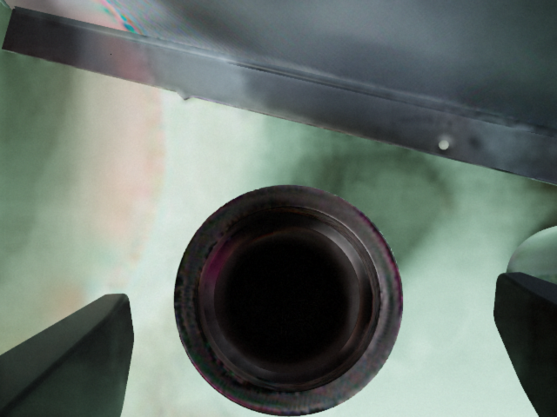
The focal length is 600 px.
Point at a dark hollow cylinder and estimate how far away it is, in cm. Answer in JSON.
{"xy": [296, 272], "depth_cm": 21.3}
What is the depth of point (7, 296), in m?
0.227
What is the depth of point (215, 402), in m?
0.221
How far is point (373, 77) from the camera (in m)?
0.228
